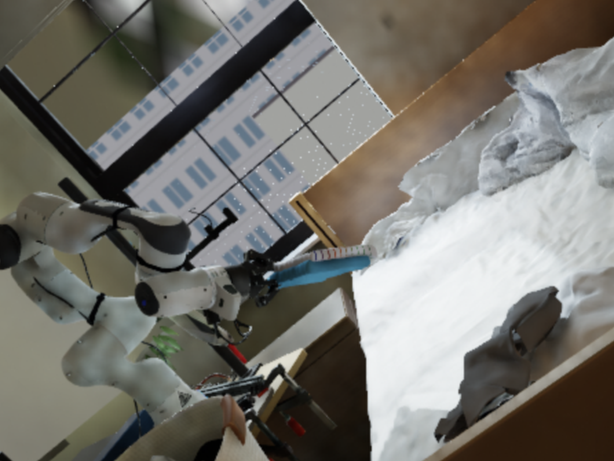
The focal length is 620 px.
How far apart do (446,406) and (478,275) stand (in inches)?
18.99

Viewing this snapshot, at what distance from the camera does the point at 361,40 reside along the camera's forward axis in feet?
8.177

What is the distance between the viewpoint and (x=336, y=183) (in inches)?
101.98

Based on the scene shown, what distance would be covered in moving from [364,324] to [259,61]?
1.291 metres

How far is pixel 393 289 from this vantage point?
6.442 feet

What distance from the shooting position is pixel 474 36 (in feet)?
8.120

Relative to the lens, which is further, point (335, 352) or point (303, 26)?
point (303, 26)

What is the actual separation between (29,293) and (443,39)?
1.813 metres

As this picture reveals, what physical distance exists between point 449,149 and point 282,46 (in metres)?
0.868

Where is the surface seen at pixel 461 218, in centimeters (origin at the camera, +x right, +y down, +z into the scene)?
(51.6, -4.1, 204.7)

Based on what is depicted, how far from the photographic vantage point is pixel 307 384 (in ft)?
7.381

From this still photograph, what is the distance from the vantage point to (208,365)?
2563mm

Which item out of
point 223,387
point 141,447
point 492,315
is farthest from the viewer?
point 223,387

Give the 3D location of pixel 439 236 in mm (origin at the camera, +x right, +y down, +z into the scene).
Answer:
(446, 18, 2068)

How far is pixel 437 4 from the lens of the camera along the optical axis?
8.043ft

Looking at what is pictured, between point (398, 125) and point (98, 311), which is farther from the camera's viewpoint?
point (398, 125)

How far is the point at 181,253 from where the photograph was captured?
128.4 centimetres
